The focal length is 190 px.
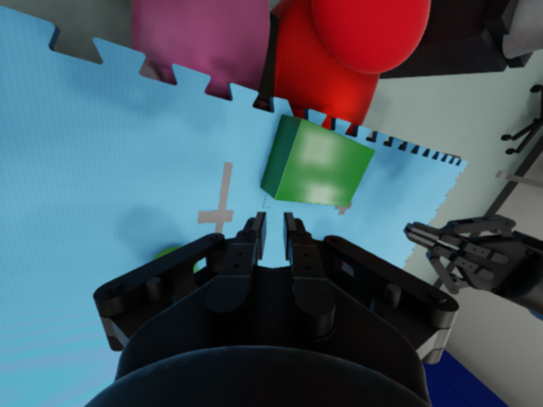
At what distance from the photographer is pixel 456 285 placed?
0.282 meters

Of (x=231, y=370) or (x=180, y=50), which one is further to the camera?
(x=180, y=50)

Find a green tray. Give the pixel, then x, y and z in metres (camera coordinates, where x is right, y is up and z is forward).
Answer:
[309, 160], at (0.049, 0.056, 0.253)

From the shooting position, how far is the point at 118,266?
0.240 metres

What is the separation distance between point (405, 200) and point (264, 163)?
0.464m

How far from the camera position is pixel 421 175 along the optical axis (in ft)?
1.695

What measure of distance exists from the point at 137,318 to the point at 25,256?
0.233 metres

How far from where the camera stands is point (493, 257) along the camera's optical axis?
0.247 metres

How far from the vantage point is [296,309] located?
0.056 metres

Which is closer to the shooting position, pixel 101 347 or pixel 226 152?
pixel 226 152

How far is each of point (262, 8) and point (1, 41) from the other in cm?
26.2

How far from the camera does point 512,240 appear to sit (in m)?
0.244

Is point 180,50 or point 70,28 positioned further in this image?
point 70,28

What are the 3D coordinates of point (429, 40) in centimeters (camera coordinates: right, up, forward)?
(25.5, 26.3, 31.2)

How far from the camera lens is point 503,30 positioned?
258 millimetres

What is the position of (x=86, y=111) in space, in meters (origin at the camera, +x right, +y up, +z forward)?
(-0.160, 0.080, 0.168)

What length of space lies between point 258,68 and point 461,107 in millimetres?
1539

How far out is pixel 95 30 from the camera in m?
0.407
